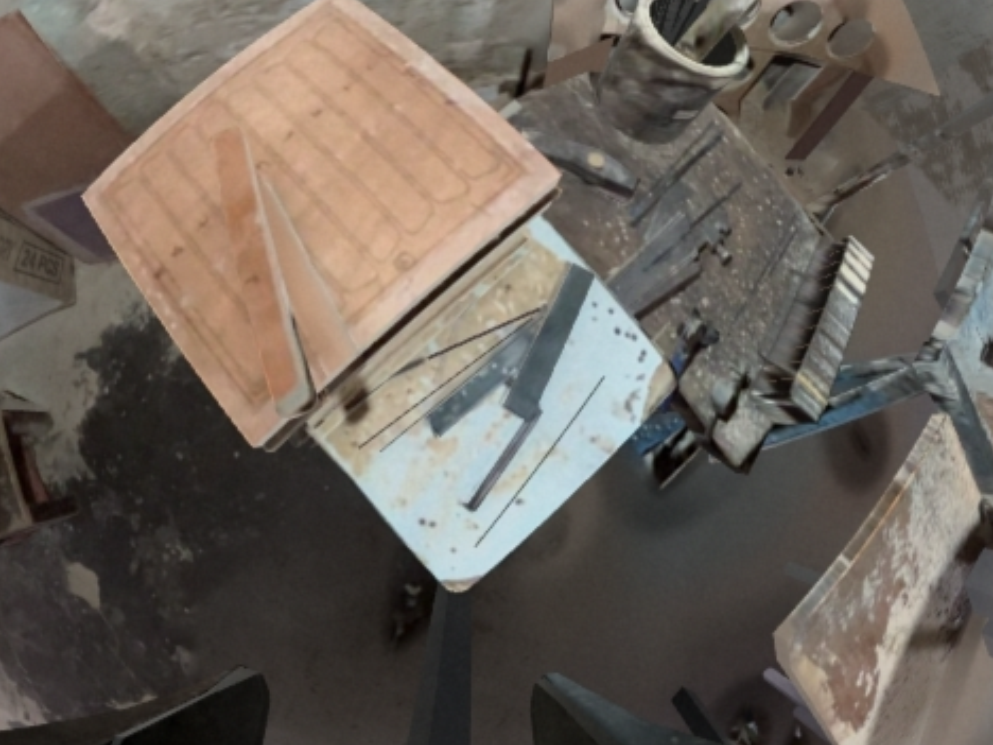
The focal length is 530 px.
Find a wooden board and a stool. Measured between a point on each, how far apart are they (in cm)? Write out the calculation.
Wooden board: pixel (376, 236), depth ≈ 28.9 cm
Stool: pixel (427, 476), depth ≈ 42.1 cm
Gap across the image ≈ 15.7 cm
Depth gap = 42.1 − 28.9 = 13.2 cm
Distance = √(gap across the image² + depth gap²) = √(15.7² + 13.2²) = 20.5 cm
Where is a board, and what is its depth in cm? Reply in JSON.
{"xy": [527, 249], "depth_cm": 40.8}
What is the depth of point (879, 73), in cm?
66.3
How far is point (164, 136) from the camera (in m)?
0.30
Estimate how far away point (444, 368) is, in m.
0.42
